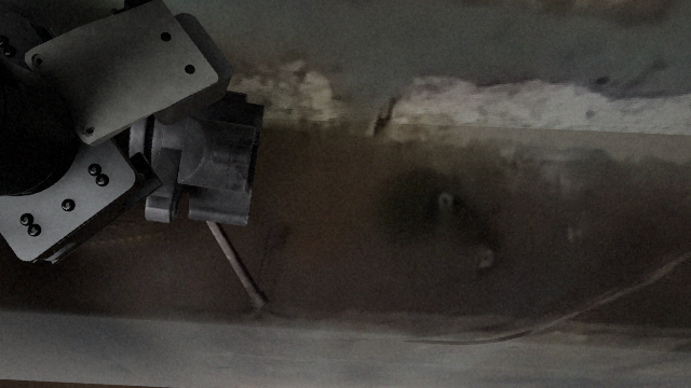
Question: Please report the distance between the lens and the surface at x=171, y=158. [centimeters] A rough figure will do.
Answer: 43 cm.

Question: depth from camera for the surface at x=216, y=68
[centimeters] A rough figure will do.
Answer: 28 cm.

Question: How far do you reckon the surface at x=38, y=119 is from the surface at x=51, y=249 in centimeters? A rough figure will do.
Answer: 7 cm.

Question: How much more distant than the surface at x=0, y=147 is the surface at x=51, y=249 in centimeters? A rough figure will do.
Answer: 5 cm.

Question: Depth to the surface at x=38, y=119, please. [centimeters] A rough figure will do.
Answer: 22 cm.

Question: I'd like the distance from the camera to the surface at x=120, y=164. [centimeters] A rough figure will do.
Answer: 26 cm.

